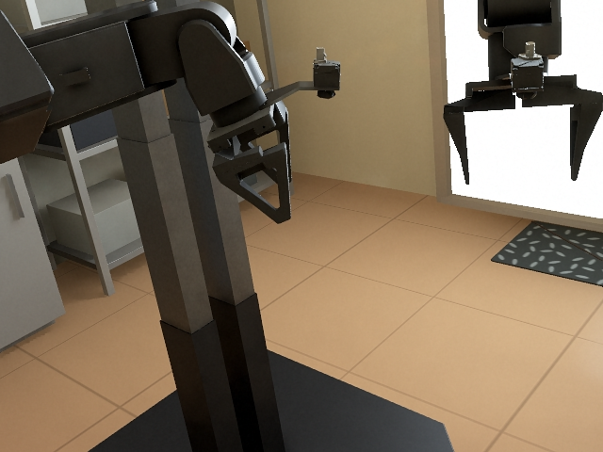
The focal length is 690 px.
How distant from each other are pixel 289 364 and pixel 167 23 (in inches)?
41.94

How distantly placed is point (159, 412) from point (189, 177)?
2.042 ft

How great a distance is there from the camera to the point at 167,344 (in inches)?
44.26

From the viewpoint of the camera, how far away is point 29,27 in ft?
6.93

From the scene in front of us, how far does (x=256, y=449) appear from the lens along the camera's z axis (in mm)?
1259

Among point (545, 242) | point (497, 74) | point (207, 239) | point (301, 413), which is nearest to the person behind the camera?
point (497, 74)

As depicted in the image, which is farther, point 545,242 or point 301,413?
point 545,242

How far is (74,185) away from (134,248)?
365 millimetres

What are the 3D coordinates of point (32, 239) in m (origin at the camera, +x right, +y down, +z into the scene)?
(-0.850, 0.043, 2.181)

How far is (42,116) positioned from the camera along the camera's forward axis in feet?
1.74

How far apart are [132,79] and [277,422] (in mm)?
818

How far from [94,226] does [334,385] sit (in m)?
1.26

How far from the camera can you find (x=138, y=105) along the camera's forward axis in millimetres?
919

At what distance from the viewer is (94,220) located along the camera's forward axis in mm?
2388

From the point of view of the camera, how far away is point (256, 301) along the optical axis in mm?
1156

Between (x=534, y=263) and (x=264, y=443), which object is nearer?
(x=264, y=443)

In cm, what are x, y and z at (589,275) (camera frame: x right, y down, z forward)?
(91.2, 15.7, 218.6)

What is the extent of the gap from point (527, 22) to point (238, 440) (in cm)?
83.5

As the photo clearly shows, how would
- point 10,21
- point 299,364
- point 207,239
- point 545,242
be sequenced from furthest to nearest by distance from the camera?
point 545,242 > point 10,21 > point 299,364 > point 207,239

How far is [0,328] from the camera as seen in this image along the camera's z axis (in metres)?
2.15

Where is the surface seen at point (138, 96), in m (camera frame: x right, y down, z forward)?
(-0.148, -0.117, 0.625)

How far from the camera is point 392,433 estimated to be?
1.31 metres

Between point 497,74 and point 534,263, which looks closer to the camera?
point 497,74
